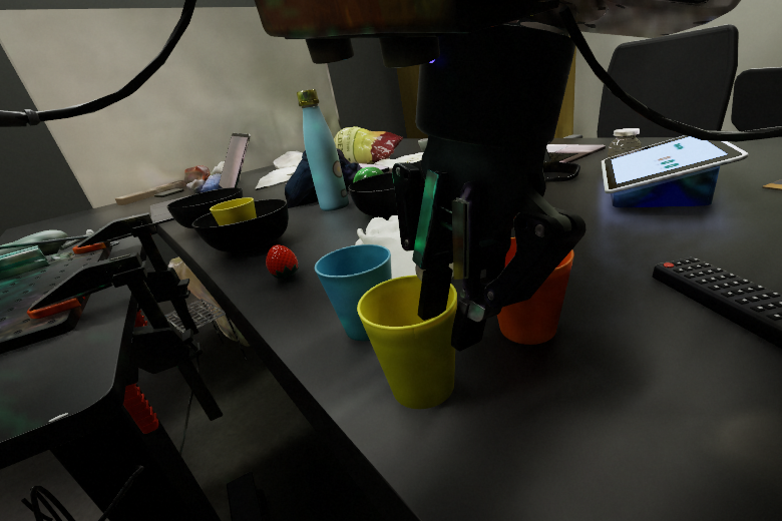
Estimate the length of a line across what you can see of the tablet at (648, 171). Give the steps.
Physical size ≈ 19.5 cm
Opposite edges: (602, 172), (719, 170)
Size in pixels = sqrt((719 - 602)^2 + (172 - 170)^2) = 117 px
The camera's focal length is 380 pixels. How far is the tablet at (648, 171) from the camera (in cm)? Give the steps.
Depth = focal length * physical size / size in pixels = 380 * 19.5 / 117 = 63.3 cm
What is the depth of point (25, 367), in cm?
32.0
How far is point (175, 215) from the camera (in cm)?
87.8
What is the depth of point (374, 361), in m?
0.38
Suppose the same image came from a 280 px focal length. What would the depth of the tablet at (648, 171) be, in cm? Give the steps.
Depth = focal length * physical size / size in pixels = 280 * 19.5 / 117 = 46.7 cm
